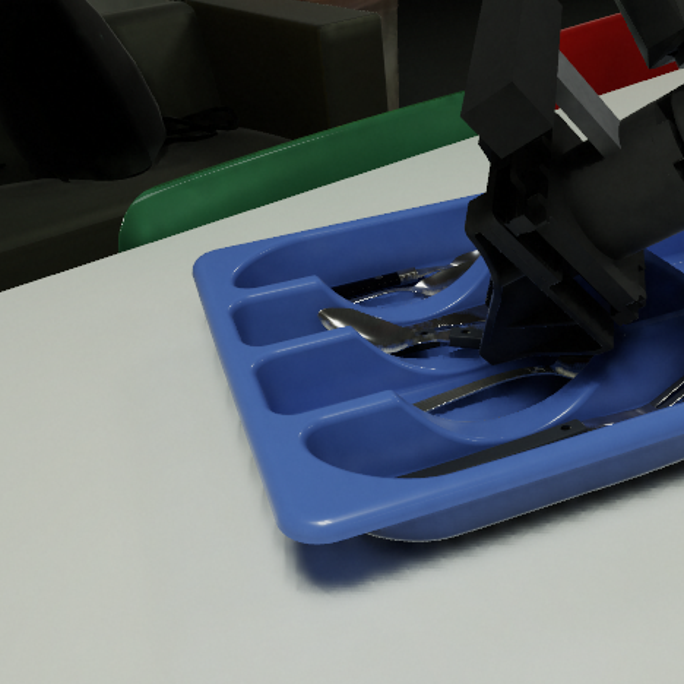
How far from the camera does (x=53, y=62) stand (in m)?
1.796

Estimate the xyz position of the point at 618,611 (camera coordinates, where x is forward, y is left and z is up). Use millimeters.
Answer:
(338, -110, -107)

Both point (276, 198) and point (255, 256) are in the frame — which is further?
point (276, 198)

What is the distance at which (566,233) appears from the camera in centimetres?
36.0

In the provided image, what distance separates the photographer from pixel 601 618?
336mm

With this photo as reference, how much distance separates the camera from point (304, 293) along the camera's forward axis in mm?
510

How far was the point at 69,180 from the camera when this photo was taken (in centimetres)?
194.2

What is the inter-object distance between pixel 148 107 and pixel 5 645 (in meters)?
1.786

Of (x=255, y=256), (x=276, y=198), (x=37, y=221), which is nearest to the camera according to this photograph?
(x=255, y=256)

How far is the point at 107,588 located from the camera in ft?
1.252

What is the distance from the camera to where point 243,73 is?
214.2cm

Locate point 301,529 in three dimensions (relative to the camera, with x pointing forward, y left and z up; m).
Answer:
(0.333, 0.015, -0.072)

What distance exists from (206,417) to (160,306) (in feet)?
0.487

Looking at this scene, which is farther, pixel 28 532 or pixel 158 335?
pixel 158 335

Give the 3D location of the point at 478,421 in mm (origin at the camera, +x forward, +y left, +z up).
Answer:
(437, -71, -41)

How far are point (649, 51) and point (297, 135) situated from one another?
173.3cm

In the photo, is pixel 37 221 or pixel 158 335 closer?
pixel 158 335

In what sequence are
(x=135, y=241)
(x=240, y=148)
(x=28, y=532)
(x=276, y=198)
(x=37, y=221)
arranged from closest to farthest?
(x=28, y=532) → (x=135, y=241) → (x=276, y=198) → (x=37, y=221) → (x=240, y=148)

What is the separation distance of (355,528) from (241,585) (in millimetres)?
71

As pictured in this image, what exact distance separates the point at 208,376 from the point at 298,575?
17.7 cm

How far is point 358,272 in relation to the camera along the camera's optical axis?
588mm

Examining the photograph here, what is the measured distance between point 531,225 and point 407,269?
231mm

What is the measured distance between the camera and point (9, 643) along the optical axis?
362 millimetres
